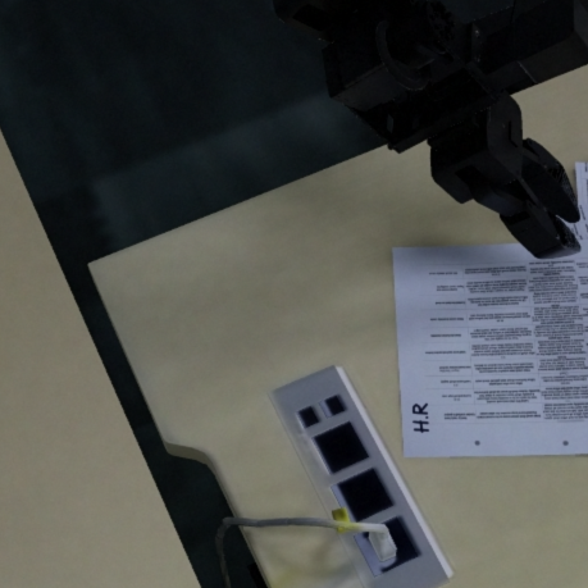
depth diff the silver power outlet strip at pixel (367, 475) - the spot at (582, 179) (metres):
-0.143
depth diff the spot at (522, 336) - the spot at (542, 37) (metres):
0.188
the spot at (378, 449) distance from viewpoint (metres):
0.878
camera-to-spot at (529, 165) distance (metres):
0.895
